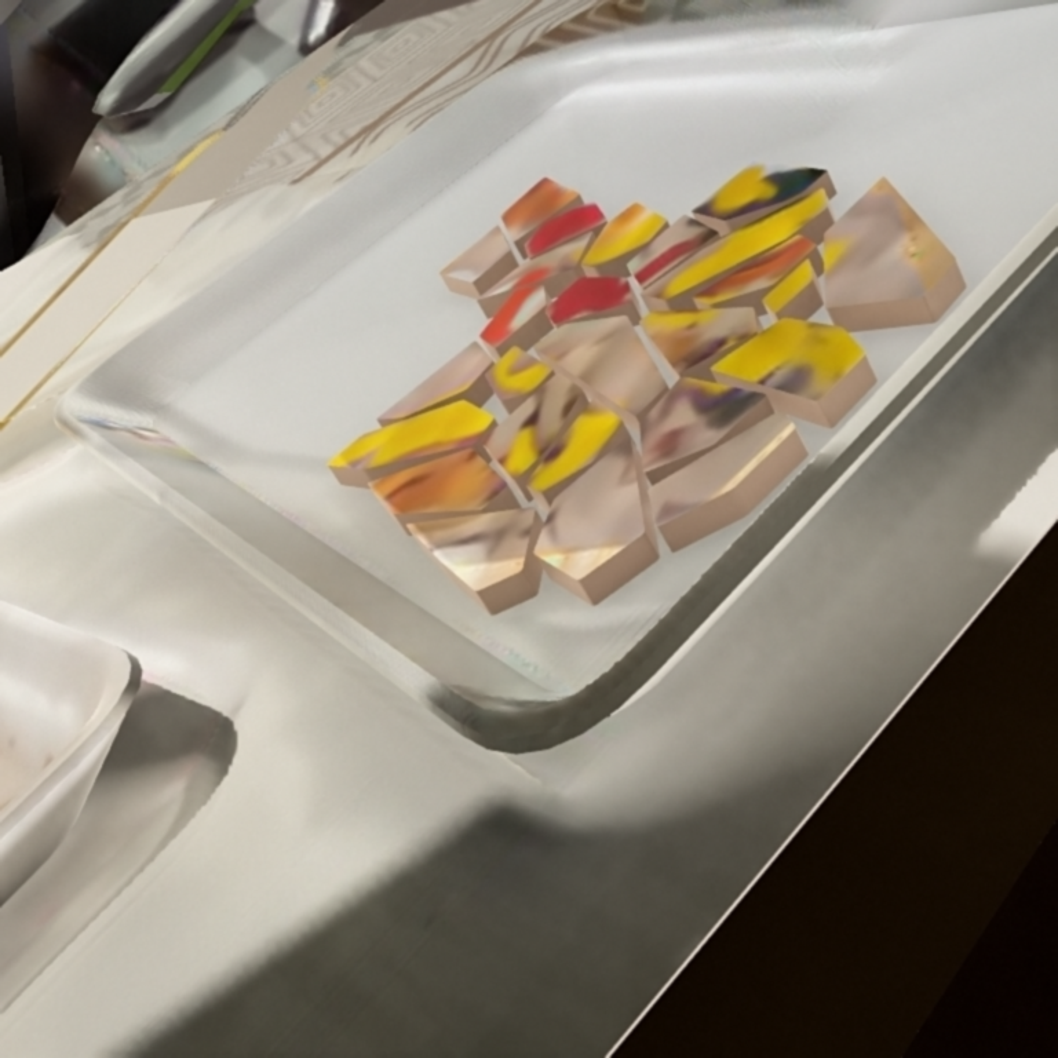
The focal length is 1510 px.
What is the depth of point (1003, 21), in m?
0.35
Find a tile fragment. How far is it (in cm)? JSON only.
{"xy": [656, 259], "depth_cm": 32.2}
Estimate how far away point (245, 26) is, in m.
1.51
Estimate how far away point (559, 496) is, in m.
0.26
